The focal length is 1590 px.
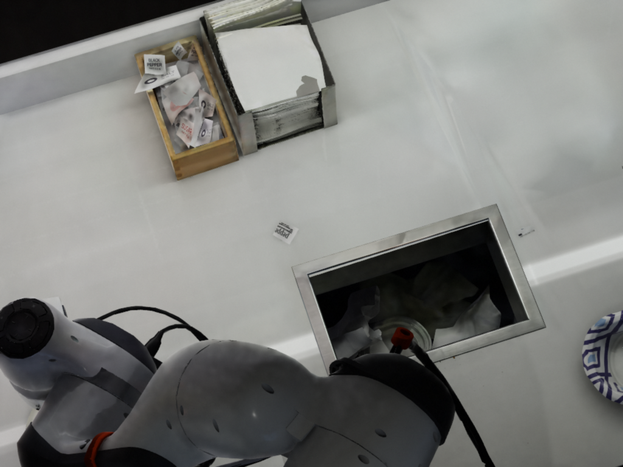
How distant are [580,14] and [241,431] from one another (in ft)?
3.556

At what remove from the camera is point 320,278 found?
214.1 cm

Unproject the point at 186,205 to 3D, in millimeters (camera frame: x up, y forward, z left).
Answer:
(38, 2169, 170)

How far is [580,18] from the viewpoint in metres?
2.263

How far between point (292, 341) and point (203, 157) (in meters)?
0.282

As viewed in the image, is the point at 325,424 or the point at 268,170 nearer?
the point at 325,424

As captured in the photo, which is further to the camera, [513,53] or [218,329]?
[513,53]

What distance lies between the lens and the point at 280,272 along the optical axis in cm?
212.0

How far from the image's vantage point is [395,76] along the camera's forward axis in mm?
2238

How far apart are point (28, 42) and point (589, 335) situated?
0.847m

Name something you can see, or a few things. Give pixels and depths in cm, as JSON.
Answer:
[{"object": "napkin", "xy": [287, 48], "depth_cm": 213.9}, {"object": "pink packet", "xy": [167, 103], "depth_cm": 217.6}, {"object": "salt packet", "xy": [152, 81], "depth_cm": 217.8}, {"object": "sugar packet", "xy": [184, 126], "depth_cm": 215.5}]

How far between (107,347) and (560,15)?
92.3 centimetres

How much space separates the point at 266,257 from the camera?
6.989ft

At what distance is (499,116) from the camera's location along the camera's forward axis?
2203mm

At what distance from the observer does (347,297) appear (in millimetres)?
2449

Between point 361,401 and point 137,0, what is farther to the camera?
point 137,0

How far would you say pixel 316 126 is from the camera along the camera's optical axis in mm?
2203

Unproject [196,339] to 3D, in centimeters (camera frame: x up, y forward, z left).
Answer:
(-13.9, 208.5, 15.1)
